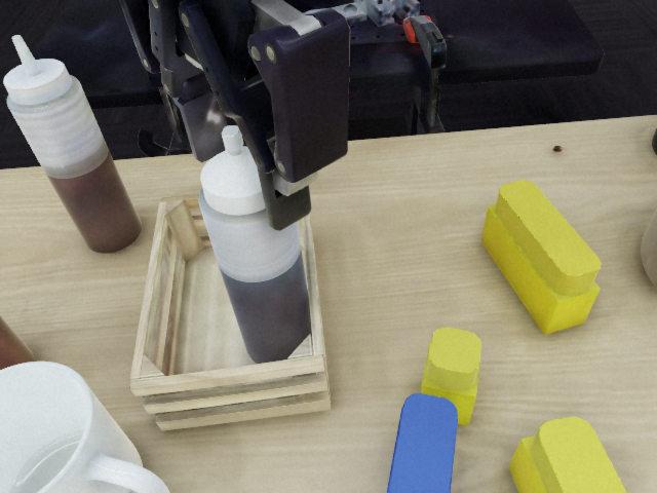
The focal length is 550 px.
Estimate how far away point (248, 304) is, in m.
0.315
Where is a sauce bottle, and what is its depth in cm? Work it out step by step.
Location: (103, 214)
Endpoints: (49, 180), (108, 150)
Apparent size = √((108 − 49)² + (180 − 150)²) = 66 px
Actual size ≈ 4.7 cm
Distance = focal length × actual size / apparent size = 550 × 4.7 / 66 = 39.2 cm
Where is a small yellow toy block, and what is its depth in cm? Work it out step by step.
Location: (457, 366)
Endpoints: (424, 370), (478, 380)
Apparent size = √((478 − 424)² + (380 − 370)²) = 55 px
Actual size ≈ 3.1 cm
Distance = focal length × actual size / apparent size = 550 × 3.1 / 55 = 31.0 cm
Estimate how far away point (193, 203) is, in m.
0.413
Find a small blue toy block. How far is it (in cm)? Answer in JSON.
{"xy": [436, 426], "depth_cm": 27.8}
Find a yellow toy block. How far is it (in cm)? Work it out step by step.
Location: (556, 261)
Endpoints: (499, 189), (586, 317)
Apparent size = √((586 − 499)² + (317 − 189)²) = 155 px
Actual size ≈ 10.5 cm
Distance = focal length × actual size / apparent size = 550 × 10.5 / 155 = 37.3 cm
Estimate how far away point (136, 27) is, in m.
0.260
